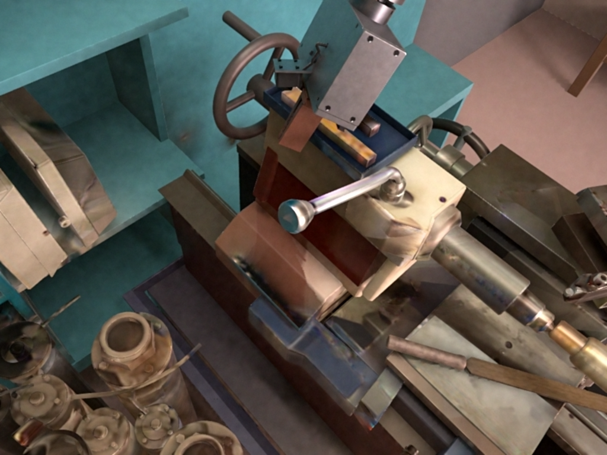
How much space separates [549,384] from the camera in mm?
656

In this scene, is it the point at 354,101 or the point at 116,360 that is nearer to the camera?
the point at 354,101

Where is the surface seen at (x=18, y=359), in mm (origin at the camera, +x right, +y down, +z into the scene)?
(-531, 245, 917)

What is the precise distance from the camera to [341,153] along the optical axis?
58.0cm

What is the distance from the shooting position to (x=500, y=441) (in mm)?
613

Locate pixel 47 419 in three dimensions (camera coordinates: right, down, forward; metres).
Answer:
(-0.434, 0.326, 0.835)

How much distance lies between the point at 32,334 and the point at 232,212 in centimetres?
44.6

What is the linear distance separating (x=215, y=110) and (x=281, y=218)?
0.304 metres

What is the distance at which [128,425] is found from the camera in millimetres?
882

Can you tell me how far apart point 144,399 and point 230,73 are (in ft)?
2.024

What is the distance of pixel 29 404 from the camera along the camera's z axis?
842mm

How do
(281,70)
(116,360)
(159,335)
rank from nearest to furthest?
(281,70)
(116,360)
(159,335)

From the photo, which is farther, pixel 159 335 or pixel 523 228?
pixel 159 335

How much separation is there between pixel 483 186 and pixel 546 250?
4.78 inches

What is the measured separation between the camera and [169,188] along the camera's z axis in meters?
0.913

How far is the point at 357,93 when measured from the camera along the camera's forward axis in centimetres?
43.1

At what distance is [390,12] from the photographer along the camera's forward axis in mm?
442
